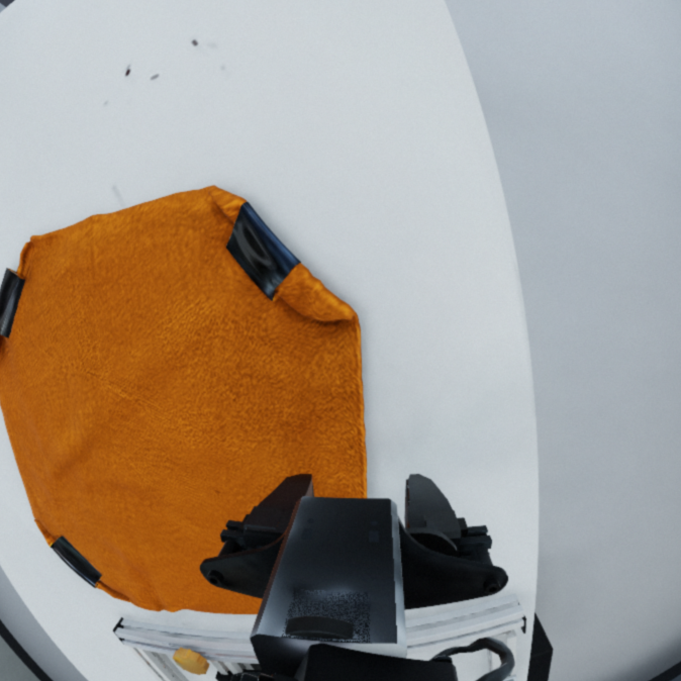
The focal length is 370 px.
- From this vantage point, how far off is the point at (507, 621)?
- 7.3 inches
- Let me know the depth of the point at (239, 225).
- 6.9 inches
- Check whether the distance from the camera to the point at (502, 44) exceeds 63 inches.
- No
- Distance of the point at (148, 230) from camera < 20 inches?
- Yes
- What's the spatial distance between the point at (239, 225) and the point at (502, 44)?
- 44.0 inches
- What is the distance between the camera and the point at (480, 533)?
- 4.7 inches
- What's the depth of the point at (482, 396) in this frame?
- 7.3 inches
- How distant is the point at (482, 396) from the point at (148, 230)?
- 8.1 inches
